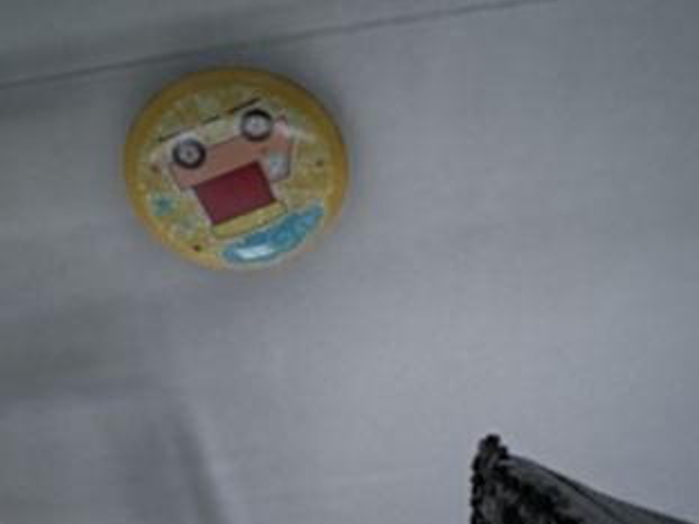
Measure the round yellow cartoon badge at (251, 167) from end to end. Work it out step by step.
Real size ≈ 4.2 cm
Edges: (124, 167), (348, 167)
Size in pixels = 348 - 124 = 224 px
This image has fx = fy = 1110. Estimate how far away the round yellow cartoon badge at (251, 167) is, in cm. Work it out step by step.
Depth = focal length * real size / size in pixels = 1110 * 4.2 / 224 = 20.8 cm
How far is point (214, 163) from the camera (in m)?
0.206
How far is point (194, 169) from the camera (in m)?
0.207
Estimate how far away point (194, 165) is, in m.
0.207
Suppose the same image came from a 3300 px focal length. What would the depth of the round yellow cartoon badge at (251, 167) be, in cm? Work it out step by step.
Depth = focal length * real size / size in pixels = 3300 * 4.2 / 224 = 61.9 cm
